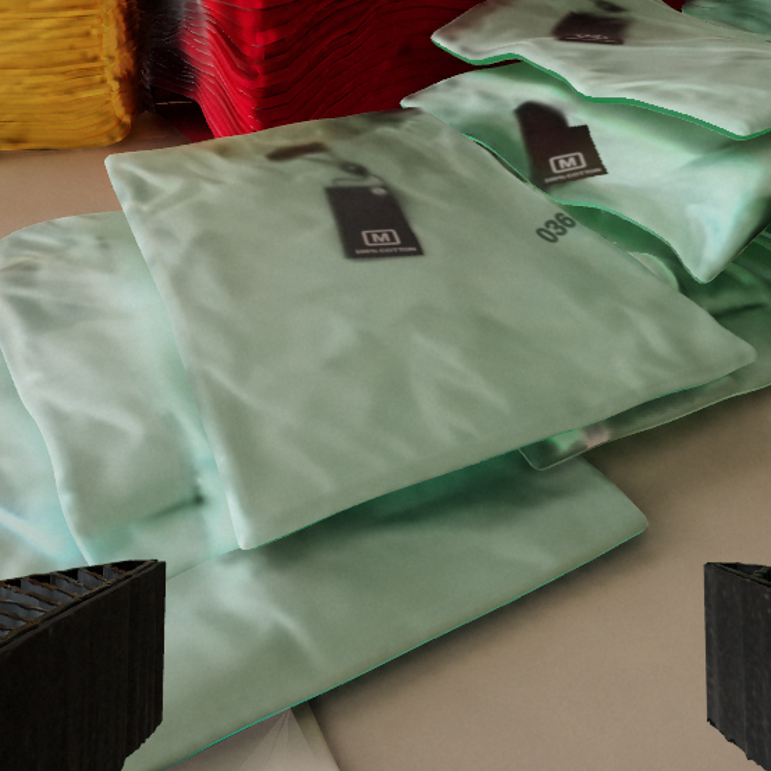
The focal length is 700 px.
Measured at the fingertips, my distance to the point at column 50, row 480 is 24.8 cm.
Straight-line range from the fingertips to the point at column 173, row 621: 16.1 cm.
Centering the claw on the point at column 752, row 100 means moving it 21.9 cm to the right and 23.5 cm up.
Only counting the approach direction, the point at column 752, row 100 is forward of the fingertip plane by 29.4 cm.
